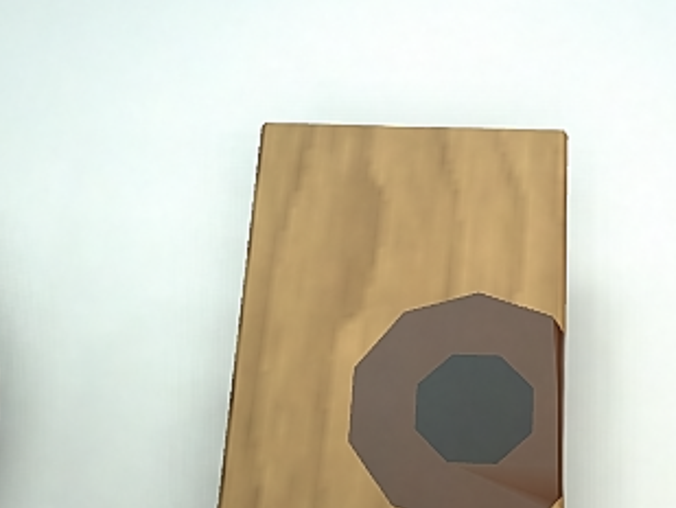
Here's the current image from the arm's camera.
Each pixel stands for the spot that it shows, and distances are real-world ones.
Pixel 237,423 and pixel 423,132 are 3 cm apart.
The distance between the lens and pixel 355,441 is 12 cm.
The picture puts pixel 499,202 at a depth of 13 cm.
